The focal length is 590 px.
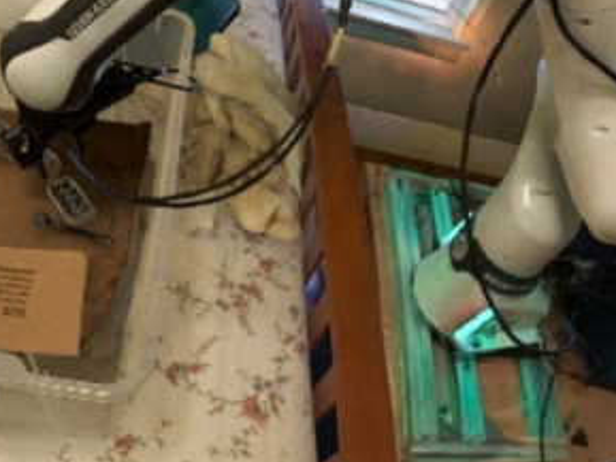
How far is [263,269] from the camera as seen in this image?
0.863m

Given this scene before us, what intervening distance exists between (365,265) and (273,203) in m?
0.179

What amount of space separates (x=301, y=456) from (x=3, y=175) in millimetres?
607

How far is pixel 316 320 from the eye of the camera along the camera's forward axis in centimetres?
84.5

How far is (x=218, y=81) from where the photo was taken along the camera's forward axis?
2.767 ft

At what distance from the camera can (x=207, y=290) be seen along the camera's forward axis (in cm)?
80.9

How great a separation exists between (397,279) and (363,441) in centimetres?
27.4

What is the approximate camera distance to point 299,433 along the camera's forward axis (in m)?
0.738

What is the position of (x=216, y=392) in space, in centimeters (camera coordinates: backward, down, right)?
(-72.2, 20.7, -11.1)

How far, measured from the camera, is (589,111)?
0.473 metres

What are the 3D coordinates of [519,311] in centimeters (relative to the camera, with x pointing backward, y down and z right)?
(-74.2, 11.0, 28.0)

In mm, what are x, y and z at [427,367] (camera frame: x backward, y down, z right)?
(-756, 180, 160)

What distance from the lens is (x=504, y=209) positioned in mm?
649

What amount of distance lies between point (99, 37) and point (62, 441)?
47.5 centimetres

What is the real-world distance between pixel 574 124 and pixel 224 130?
1.833 feet

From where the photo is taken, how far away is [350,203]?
818 mm

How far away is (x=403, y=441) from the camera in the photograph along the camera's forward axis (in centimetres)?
71.2

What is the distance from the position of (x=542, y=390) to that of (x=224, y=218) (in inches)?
21.29
